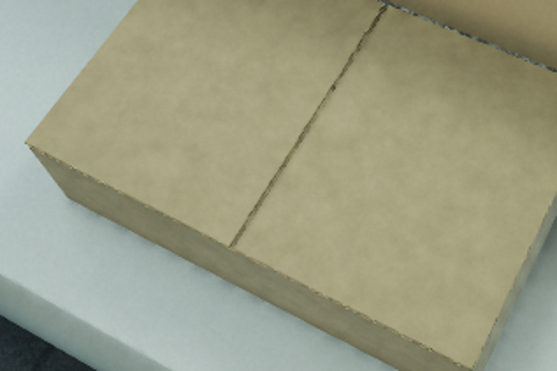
How wide is the cardboard shipping box? Tell me briefly.
roughly 33.5 cm
What's your best estimate of how long the cardboard shipping box is? Tell me briefly.
Around 50.4 cm, longest side.
Compute the depth of the cardboard shipping box in camera coordinates. Tell me briefly.
I'd say 92.9 cm.
